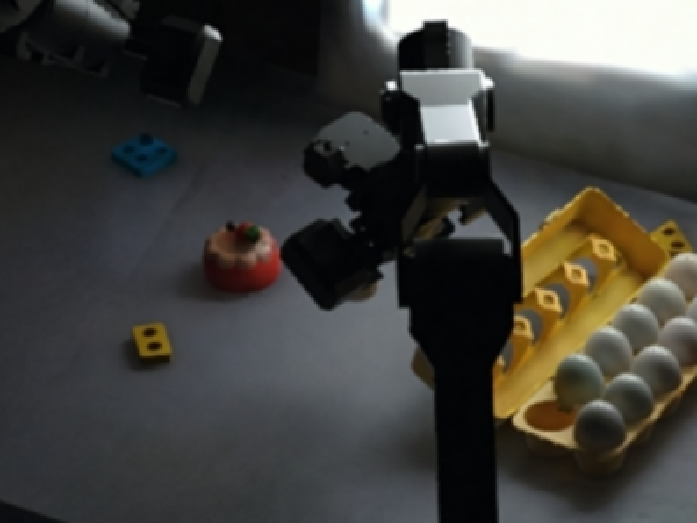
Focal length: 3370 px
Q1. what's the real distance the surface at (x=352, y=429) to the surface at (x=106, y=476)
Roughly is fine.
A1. 0.2 meters

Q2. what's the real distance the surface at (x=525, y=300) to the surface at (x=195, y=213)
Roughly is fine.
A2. 0.3 meters

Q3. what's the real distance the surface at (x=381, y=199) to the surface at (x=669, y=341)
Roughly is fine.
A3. 0.3 meters

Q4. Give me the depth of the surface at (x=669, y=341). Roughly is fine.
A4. 2.6 meters

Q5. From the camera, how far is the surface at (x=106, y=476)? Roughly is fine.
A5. 2.6 meters

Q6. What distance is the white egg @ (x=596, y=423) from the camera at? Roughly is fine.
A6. 2.6 meters

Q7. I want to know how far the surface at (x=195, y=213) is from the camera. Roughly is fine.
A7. 2.9 meters

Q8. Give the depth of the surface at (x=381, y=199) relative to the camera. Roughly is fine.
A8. 2.5 meters

